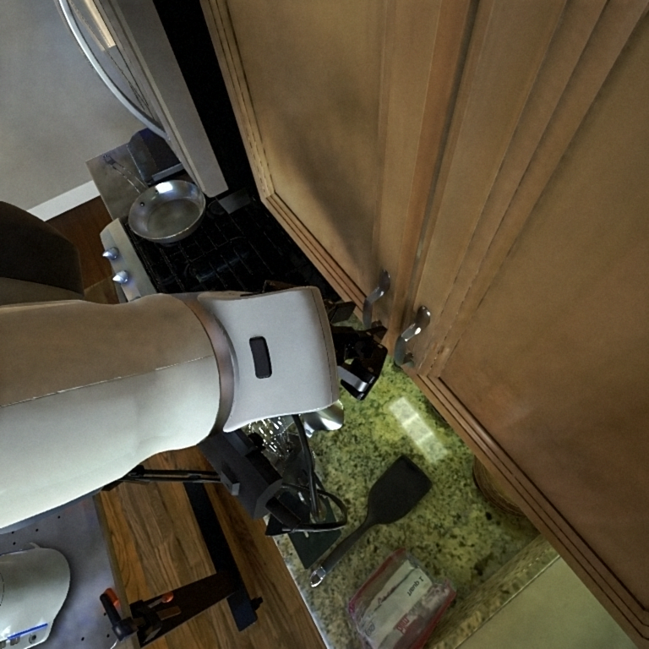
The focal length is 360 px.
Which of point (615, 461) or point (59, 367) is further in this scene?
point (615, 461)

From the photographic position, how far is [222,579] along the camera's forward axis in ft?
4.524

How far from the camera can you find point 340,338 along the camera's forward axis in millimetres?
306

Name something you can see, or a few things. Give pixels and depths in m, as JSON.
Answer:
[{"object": "clear plastic packet", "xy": [400, 613], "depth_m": 0.676}, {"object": "steel frying pan", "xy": [181, 209], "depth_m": 1.297}, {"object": "microwave door", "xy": [74, 32], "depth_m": 0.428}, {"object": "black spatula", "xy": [385, 508], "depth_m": 0.829}, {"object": "gas stove", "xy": [199, 286], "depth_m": 1.153}]

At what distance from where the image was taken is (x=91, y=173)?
1.482m

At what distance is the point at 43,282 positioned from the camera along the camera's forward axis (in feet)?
0.678

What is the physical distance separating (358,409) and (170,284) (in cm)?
74.6

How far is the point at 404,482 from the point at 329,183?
0.716 m

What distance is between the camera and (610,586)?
306 millimetres

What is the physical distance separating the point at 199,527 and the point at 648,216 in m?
1.941

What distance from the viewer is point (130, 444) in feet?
0.495

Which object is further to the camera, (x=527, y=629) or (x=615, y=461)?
(x=527, y=629)

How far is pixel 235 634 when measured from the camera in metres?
1.475

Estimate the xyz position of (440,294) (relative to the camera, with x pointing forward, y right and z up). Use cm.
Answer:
(27.6, 8.8, 2.3)

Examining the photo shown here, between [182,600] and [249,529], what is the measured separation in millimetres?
605

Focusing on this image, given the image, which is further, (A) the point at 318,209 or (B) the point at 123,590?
(B) the point at 123,590

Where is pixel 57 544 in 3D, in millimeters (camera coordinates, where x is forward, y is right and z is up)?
(794, -581, -480)

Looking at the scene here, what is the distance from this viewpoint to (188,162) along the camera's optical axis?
20.86 inches
